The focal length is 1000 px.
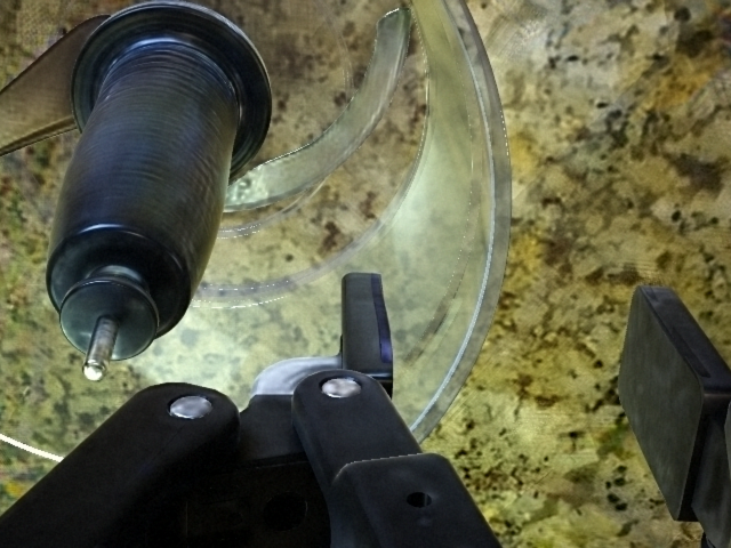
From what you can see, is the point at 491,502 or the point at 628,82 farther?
the point at 491,502

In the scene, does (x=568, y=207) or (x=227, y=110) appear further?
(x=568, y=207)

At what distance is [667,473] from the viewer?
148 mm

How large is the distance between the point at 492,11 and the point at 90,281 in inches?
7.51

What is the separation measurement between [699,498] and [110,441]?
0.080m

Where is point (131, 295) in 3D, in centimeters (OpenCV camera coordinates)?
(-5.1, 0.5, 21.7)

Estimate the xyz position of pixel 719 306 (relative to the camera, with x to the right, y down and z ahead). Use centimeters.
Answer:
(13.3, 1.2, 38.2)

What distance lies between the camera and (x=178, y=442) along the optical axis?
0.370ft

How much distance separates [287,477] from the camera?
4.79 inches

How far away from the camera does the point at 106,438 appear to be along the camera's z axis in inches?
4.41

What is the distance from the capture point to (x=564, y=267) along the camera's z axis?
0.382 m

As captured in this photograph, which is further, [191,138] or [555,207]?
[555,207]

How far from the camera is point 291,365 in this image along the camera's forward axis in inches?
5.55

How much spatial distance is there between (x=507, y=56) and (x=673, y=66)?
0.186ft

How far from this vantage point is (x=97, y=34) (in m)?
0.311

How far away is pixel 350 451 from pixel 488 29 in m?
0.263

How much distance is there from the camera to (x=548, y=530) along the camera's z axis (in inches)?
16.89
